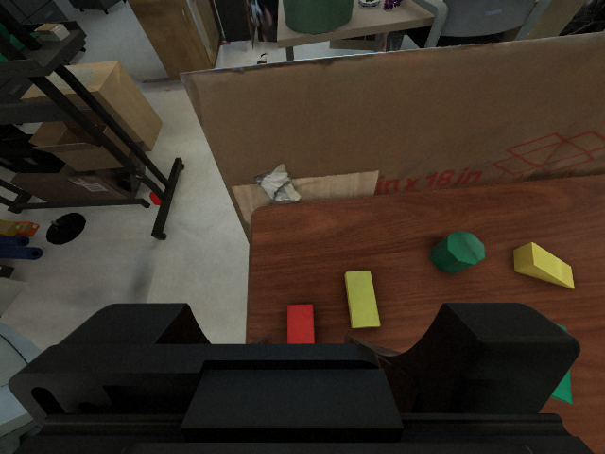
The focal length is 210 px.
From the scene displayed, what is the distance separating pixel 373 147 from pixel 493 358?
11.01 inches

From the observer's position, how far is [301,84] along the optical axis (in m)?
0.22

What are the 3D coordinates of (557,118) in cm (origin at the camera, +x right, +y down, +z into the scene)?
(31.8, -13.5, 26.6)

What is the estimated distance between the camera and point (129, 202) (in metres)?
1.20

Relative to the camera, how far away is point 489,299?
0.25 meters

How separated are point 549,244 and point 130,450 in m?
0.42

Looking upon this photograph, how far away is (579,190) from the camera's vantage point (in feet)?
1.01

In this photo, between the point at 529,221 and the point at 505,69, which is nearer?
the point at 505,69

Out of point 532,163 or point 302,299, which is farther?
point 532,163

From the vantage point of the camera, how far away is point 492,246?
27.5cm

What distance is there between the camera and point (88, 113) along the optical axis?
102.5cm

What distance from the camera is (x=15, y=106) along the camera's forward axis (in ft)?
2.32

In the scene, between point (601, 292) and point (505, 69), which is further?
point (601, 292)

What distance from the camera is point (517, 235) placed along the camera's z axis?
280mm

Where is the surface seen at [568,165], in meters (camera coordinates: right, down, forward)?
(0.400, -0.093, 0.321)

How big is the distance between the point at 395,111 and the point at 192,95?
22.6cm

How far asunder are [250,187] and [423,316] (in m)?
0.28

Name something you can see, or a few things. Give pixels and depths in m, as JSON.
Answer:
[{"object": "yellow triangular block", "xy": [544, 261], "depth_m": 0.242}, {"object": "crumpled white wrapper", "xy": [281, 178], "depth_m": 0.304}, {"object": "red block", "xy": [300, 332], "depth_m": 0.227}, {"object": "green block", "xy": [455, 252], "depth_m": 0.233}]
